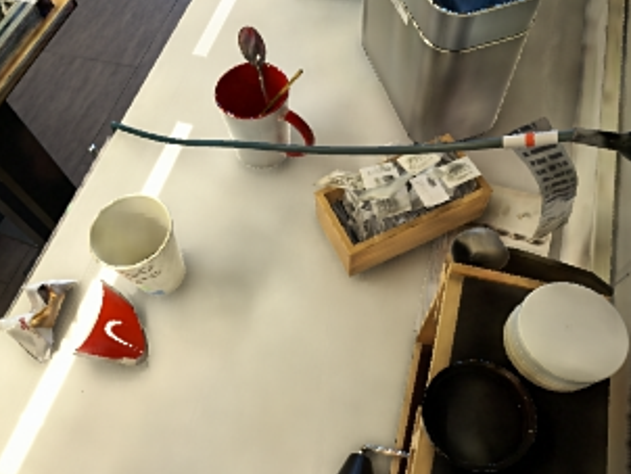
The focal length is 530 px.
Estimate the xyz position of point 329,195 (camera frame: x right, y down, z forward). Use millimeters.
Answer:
(13, -51, 618)

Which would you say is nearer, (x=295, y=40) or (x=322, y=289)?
(x=322, y=289)

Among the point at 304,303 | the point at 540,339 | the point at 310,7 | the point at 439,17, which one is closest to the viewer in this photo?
the point at 540,339

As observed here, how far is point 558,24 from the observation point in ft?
2.614

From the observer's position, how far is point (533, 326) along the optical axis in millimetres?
361

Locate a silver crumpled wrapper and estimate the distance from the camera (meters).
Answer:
[36, 335], 0.584 meters

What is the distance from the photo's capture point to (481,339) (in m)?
0.394

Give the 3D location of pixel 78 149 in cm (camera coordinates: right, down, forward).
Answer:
(-84.2, -31.6, 181.9)

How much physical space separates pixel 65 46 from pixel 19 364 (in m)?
1.851

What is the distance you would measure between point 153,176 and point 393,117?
0.337m

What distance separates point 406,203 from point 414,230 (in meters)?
0.035

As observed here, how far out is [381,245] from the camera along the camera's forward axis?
0.591 m

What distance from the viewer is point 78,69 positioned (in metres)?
1.996

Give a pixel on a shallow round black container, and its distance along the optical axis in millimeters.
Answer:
(458, 422), 367 millimeters

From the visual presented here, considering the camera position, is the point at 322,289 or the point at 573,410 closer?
the point at 573,410

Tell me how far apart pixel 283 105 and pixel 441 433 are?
39.4cm

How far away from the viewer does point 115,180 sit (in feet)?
2.318

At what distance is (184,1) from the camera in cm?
214.4

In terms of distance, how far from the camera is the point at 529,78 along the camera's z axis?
753 millimetres
